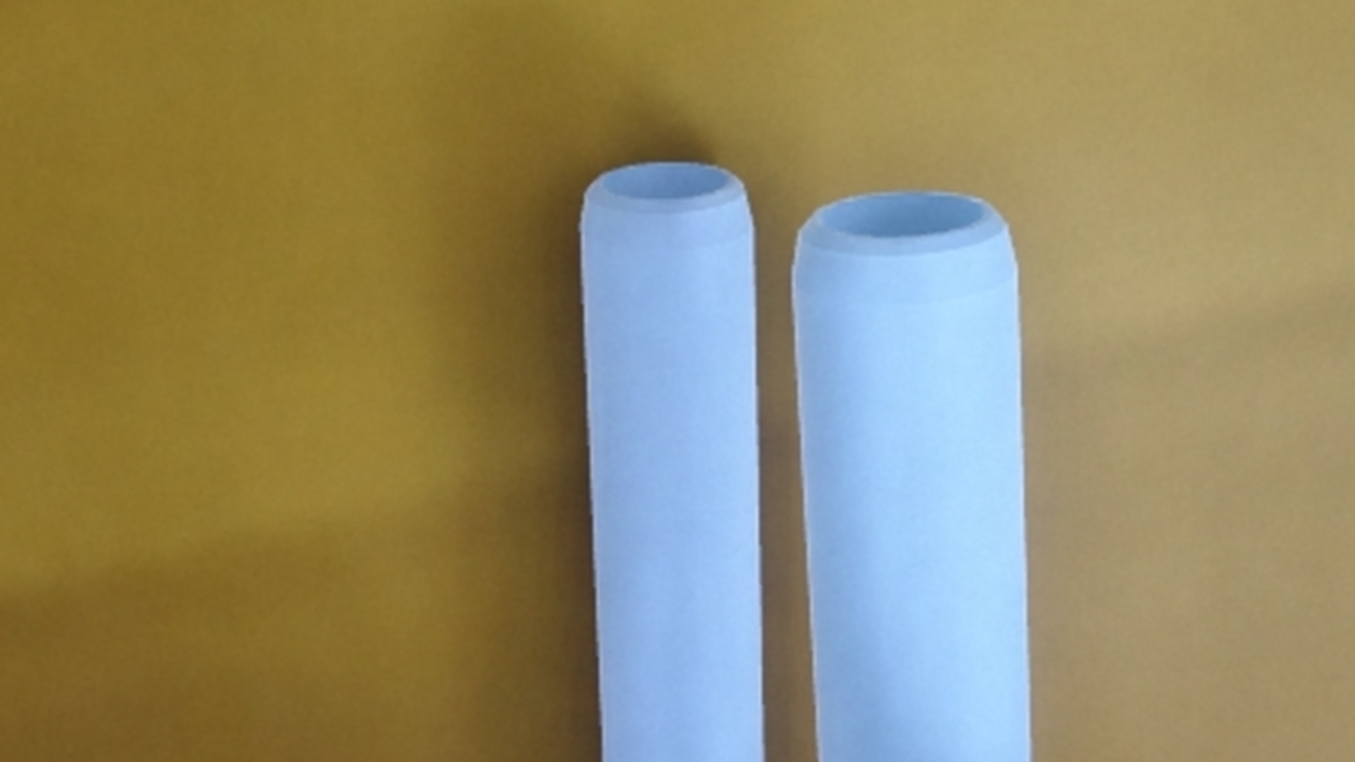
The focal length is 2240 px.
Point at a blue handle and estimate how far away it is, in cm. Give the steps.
Pixel: (663, 492)
Opposite edges: (599, 650), (761, 643)
Size in pixels = sqrt((761 - 599)^2 + (650 - 643)^2) = 162 px
Actual size: about 1.3 cm
Distance from the camera = focal length * actual size / size in pixels = 2240 * 1.3 / 162 = 18.0 cm
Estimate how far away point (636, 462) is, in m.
0.174
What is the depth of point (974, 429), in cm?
13.1
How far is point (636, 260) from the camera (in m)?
0.168
